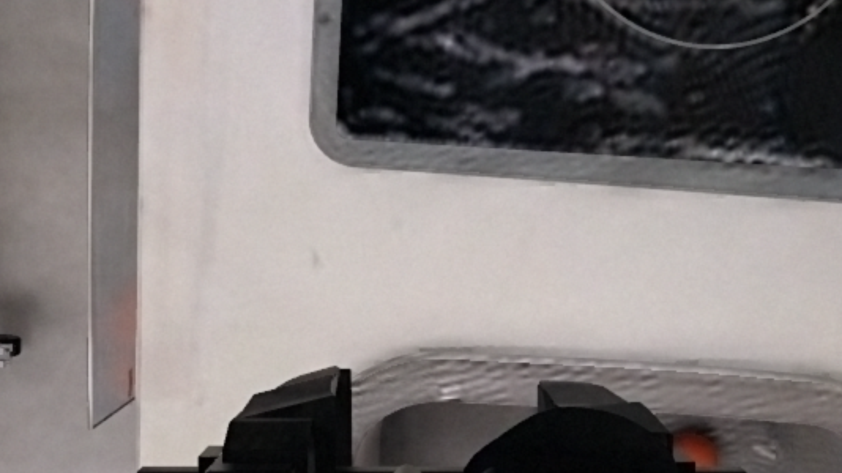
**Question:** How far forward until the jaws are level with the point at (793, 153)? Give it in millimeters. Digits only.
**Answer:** 64

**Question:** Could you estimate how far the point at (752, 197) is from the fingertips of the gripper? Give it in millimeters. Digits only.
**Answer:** 119

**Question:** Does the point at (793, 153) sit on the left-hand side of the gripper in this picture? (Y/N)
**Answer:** N

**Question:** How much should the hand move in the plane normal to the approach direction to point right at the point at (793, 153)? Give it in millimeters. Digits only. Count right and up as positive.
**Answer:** (95, 60)

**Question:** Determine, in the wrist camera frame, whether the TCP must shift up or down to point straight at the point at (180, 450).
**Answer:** down

